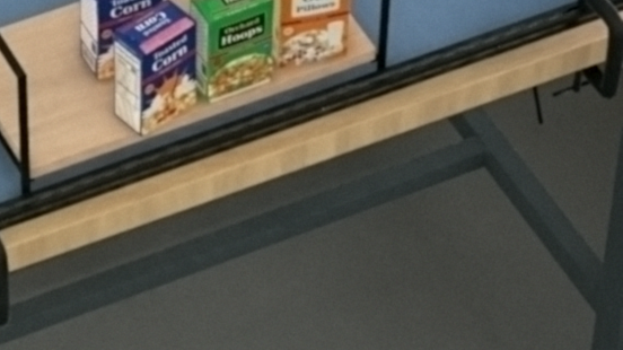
To fit around the blue cereal box at pixel (145,61), the fingers should spread 9 centimeters.
